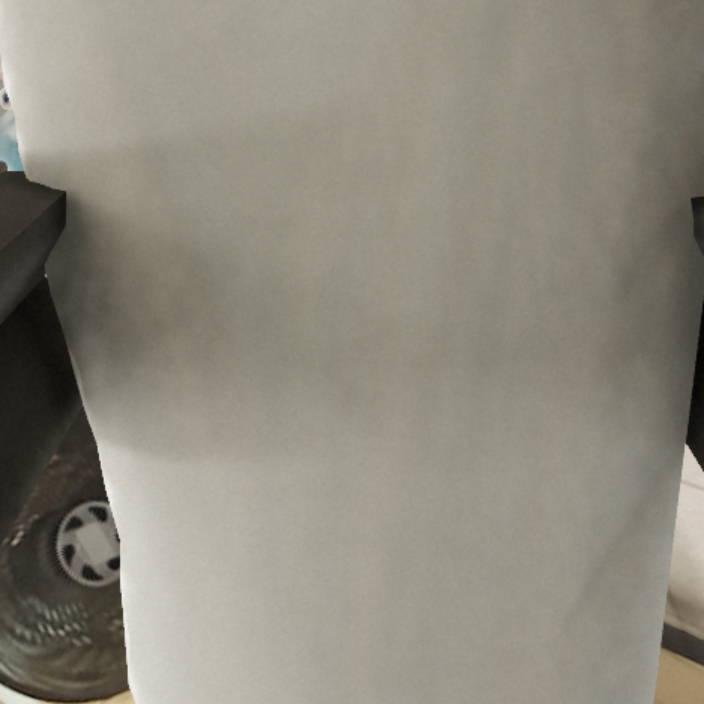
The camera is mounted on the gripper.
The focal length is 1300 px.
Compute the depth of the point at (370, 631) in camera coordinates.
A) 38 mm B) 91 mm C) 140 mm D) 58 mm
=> B
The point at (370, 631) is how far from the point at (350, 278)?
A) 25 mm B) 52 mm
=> A
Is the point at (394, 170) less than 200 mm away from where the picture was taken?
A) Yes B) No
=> A
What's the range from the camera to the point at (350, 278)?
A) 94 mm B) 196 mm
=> A
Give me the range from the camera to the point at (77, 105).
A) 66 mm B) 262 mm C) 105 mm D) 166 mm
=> C
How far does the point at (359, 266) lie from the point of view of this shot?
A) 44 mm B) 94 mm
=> B
